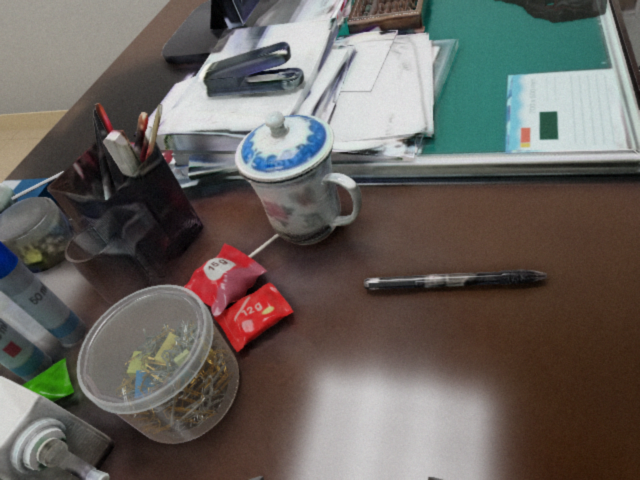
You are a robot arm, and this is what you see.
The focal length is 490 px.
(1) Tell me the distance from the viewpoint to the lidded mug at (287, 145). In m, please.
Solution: 0.41 m.
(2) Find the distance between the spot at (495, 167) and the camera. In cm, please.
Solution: Looks like 48 cm.
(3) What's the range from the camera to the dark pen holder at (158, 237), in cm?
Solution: The camera is 48 cm from the dark pen holder at (158, 237).
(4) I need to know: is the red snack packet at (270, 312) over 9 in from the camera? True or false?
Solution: True.
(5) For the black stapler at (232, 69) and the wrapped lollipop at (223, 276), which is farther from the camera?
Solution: It would be the black stapler.
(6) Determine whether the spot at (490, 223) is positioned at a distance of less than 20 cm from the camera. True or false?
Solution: False.
